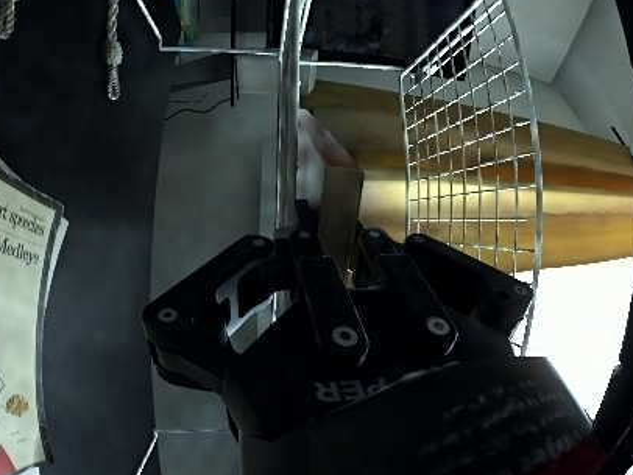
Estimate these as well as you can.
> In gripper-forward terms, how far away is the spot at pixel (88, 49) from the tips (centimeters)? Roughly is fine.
13
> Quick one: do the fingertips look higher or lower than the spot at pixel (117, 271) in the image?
higher
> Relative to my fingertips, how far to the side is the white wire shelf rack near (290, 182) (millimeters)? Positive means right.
-13
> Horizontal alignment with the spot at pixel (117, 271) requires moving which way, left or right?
left
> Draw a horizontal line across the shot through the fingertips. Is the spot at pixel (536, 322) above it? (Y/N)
N
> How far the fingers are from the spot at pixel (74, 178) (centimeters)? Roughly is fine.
22
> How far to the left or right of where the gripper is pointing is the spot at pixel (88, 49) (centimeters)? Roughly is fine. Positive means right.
-19
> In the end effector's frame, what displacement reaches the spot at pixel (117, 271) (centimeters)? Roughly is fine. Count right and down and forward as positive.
[-20, 13, 14]
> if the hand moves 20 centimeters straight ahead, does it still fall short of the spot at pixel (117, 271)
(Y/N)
N
